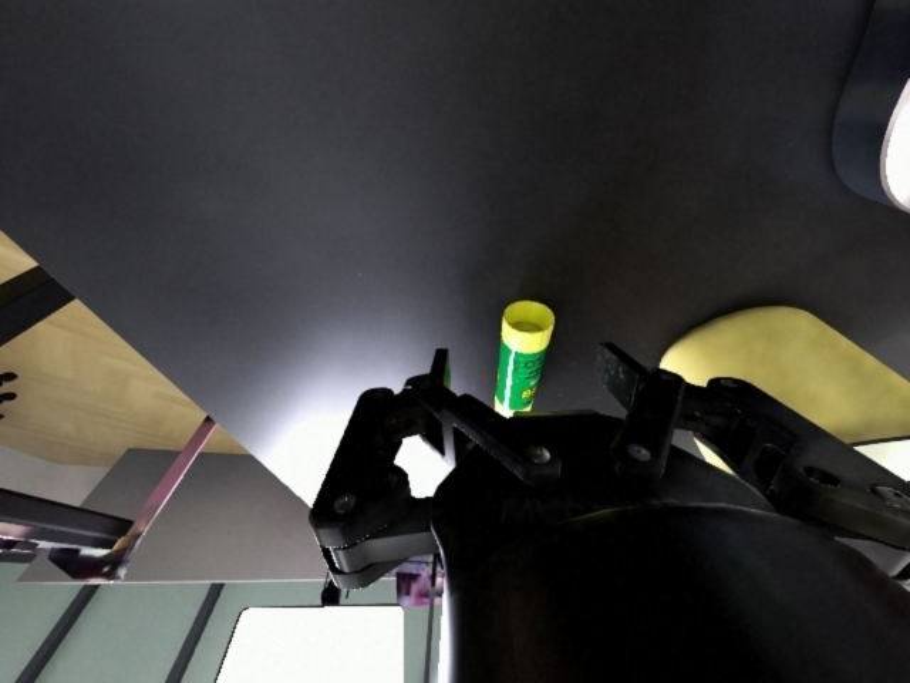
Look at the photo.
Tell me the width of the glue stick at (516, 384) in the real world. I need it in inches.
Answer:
It measures about 1.1 inches.
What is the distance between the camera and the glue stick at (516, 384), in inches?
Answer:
7.3 inches from the camera.
